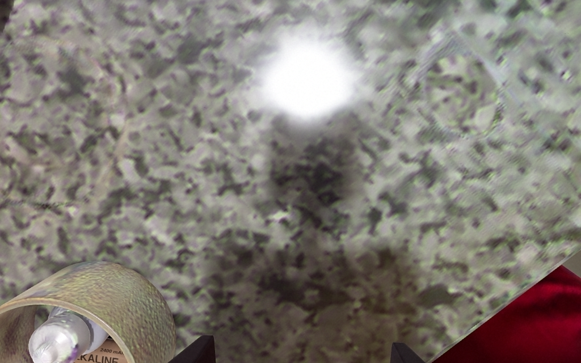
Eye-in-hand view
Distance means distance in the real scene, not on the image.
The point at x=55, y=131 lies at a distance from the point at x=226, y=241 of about 0.104 meters.
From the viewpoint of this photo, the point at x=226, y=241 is 0.228 meters away.
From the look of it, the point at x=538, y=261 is 0.222 meters from the camera.
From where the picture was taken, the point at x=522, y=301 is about 0.325 meters away.
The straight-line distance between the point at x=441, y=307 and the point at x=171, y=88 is 0.178 meters.
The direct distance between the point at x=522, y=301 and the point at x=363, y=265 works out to 0.173 meters.
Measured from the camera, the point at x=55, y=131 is 0.224 meters away.
